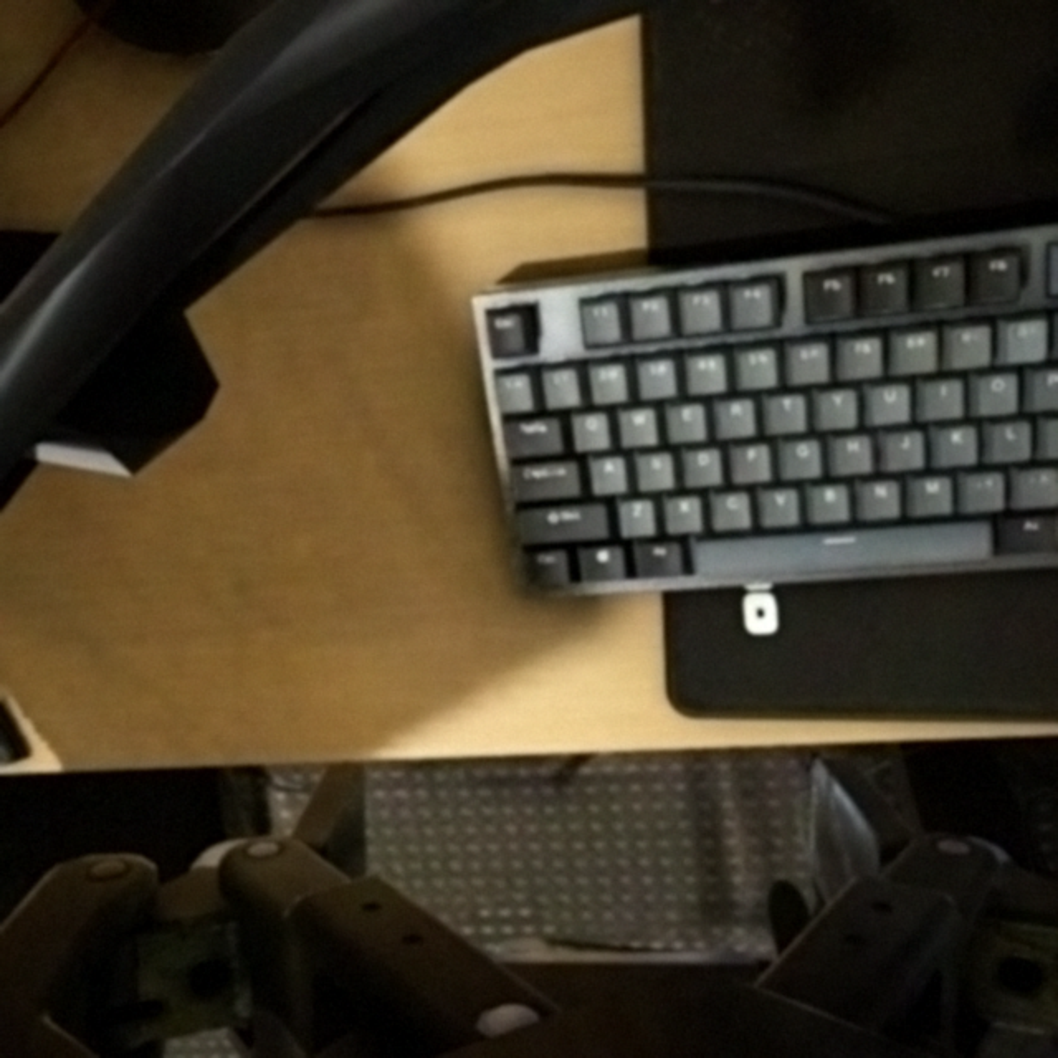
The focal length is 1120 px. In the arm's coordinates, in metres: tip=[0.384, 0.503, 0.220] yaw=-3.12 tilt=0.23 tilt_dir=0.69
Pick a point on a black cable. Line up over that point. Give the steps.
Black cable: at (609, 184)
Spot straight below the gripper: (671, 480)
Gap right in the image ≈ -0.031 m
Gap up in the image ≈ 0.114 m
Image right, in the arm's axes = (cos(yaw), sin(yaw)) = (cos(-3.12), sin(-3.12)) = (-1.000, -0.022)
Image up, in the arm's axes = (-sin(yaw), cos(yaw)) = (0.022, -1.000)
Move = gap right × image right + gap up × image up = -0.031 × (-1.000, -0.022) + 0.114 × (0.022, -1.000) = (0.034, -0.113) m
Target = tip + move = (0.384, 0.503) + (0.034, -0.113) = (0.418, 0.390) m
Distance to move = √(0.034² + (-0.113)²) = 0.118 m
Lined up already (within 0.02 m)? 0.118 ≥ 0.02, so no
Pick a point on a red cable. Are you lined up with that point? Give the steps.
Red cable: at (5, 119)
Spot straight below the gripper: (671, 480)
Gap right in the image ≈ -0.285 m
Gap up in the image ≈ 0.140 m
Image right, in the arm's axes = (cos(yaw), sin(yaw)) = (cos(-3.12), sin(-3.12)) = (-1.000, -0.022)
Image up, in the arm's axes = (-sin(yaw), cos(yaw)) = (0.022, -1.000)
Move = gap right × image right + gap up × image up = -0.285 × (-1.000, -0.022) + 0.140 × (0.022, -1.000) = (0.288, -0.134) m
Target = tip + move = (0.384, 0.503) + (0.288, -0.134) = (0.672, 0.369) m
Distance to move = √(0.288² + (-0.134)²) = 0.318 m
Lined up (within 0.02 m)? 0.318 ≥ 0.02, so no
